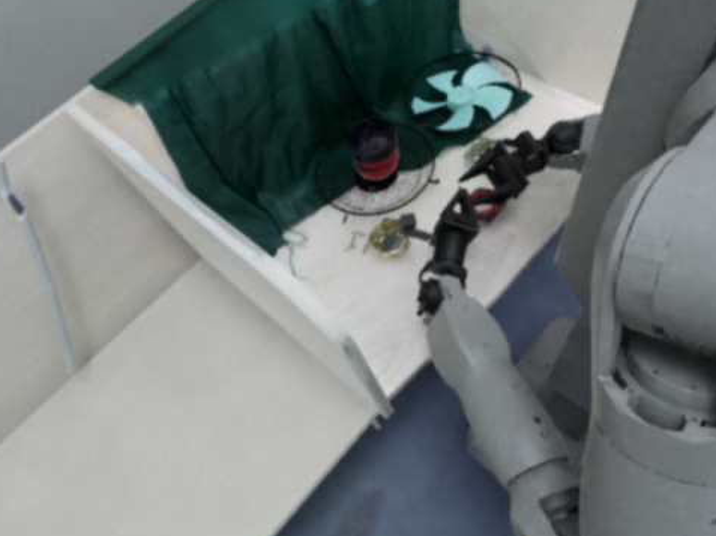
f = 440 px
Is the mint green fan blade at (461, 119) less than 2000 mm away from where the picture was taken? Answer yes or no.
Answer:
Yes
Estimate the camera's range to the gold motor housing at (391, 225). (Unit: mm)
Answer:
Its depth is about 1031 mm.
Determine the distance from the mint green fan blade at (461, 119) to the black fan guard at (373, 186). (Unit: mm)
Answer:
About 279 mm.
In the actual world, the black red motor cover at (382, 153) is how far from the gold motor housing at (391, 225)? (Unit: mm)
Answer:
Around 161 mm, point to point.
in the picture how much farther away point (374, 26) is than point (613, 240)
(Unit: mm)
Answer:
by 786 mm
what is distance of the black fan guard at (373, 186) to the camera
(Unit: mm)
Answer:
That's 1120 mm.
